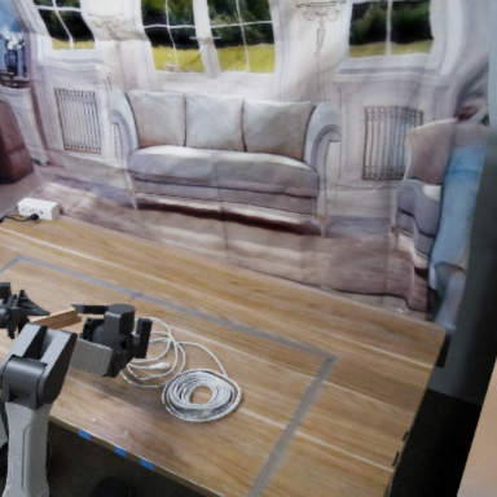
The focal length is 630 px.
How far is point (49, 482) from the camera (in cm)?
233.2
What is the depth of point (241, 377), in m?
1.534
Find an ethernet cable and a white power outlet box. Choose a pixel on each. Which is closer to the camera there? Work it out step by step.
Ethernet cable: at (189, 383), depth ≈ 151.3 cm
White power outlet box: at (49, 211), depth ≈ 219.0 cm
Comparison: 151.3 < 219.0
Answer: ethernet cable
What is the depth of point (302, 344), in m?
1.627
